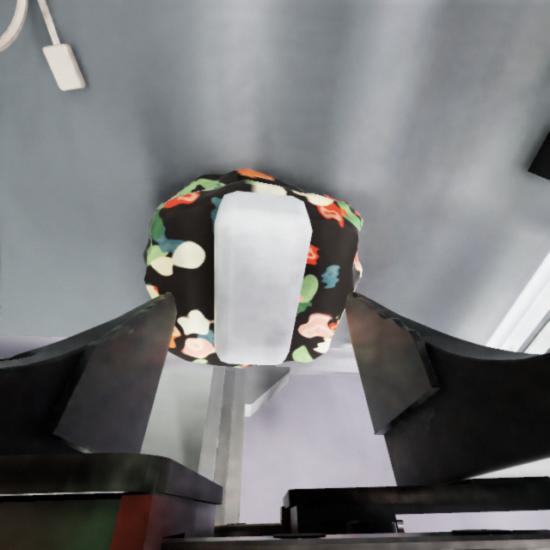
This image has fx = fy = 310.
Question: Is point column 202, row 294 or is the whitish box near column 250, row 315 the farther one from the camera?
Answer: point column 202, row 294

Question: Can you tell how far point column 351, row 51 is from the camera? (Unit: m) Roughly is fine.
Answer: 0.16

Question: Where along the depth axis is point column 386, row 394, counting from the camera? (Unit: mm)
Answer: 108

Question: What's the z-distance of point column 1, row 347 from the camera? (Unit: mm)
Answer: 261

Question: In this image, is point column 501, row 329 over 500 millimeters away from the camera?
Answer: Nope.

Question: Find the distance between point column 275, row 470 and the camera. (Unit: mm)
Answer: 232

